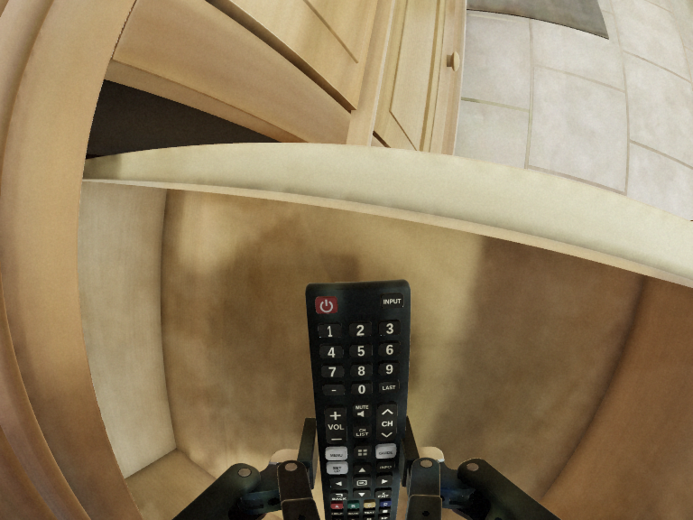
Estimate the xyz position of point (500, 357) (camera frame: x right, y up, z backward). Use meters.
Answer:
(0.088, -0.056, -0.150)

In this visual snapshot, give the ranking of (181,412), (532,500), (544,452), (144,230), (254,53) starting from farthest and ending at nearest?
(181,412) > (144,230) > (544,452) > (254,53) > (532,500)

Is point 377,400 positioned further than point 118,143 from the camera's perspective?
No

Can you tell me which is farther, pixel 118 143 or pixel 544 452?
pixel 118 143

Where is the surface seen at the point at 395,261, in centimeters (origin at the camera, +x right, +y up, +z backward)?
(2.8, -0.1, -17.0)

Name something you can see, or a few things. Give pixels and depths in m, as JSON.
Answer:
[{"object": "black remote control", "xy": [363, 318], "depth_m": 0.116}]

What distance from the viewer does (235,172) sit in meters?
0.060

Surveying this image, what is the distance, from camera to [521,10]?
1.843 feet

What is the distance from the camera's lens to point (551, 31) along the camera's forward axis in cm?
54.3

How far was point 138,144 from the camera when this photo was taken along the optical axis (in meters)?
0.240

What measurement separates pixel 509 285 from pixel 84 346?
7.40 inches

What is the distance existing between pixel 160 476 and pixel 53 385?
0.318 meters

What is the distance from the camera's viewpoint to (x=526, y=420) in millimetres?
144

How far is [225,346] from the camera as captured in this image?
9.04 inches

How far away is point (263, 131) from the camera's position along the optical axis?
14.1cm

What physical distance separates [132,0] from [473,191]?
0.105 m

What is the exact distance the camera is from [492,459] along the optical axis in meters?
0.152

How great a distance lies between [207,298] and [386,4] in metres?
0.283
